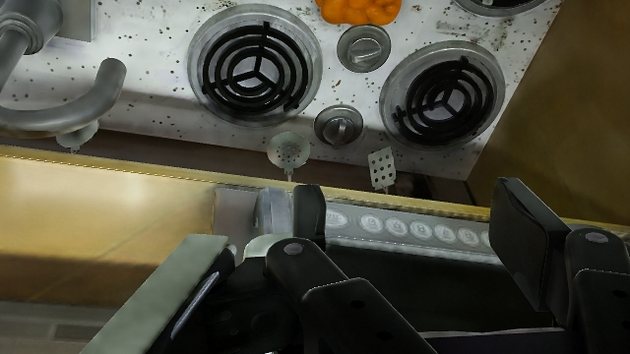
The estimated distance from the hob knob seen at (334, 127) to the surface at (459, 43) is 15.4 centimetres.
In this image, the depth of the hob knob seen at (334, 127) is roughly 61.0 centimetres.
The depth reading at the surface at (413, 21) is 55.0 centimetres.
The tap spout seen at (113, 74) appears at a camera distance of 40.6 centimetres.
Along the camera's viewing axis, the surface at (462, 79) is 57.7 centimetres out.
